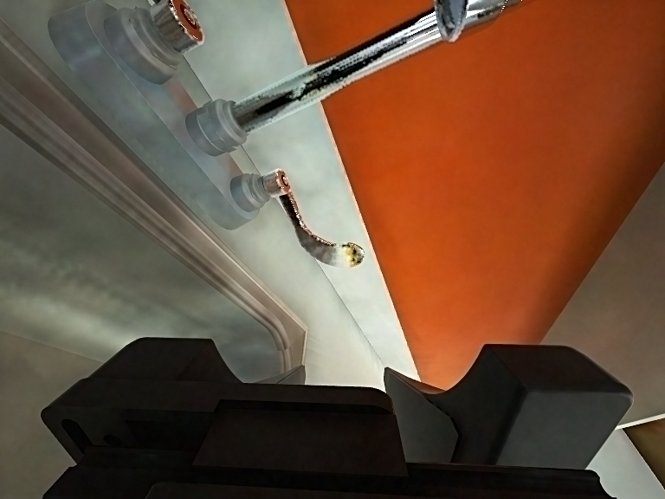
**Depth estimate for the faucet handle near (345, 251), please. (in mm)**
around 214 millimetres

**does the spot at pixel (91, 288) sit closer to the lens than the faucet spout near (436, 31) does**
no

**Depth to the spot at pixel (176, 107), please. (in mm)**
around 147 millimetres

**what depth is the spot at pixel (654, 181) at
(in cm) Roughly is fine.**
around 28 centimetres

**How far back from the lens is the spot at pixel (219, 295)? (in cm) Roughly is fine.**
around 19 centimetres

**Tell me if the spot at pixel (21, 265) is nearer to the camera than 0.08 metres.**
no

